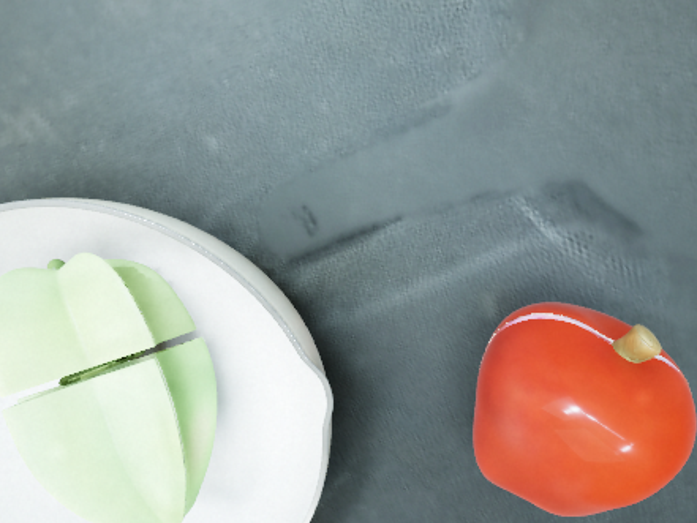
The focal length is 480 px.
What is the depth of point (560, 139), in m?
0.139
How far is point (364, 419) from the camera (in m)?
0.159
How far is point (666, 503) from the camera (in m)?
0.168
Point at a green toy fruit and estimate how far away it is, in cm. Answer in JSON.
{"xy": [138, 451], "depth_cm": 11.8}
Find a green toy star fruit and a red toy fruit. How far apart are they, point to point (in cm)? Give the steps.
Green toy star fruit: pixel (38, 337), depth ≈ 11.1 cm
Red toy fruit: pixel (547, 376), depth ≈ 10.8 cm
Offset in the image plane ≈ 11.8 cm
Depth offset = 11.1 - 10.8 = 0.3 cm
Distance = √(offset in the image plane² + depth offset²) = √(11.8² + 0.3²) = 11.8 cm
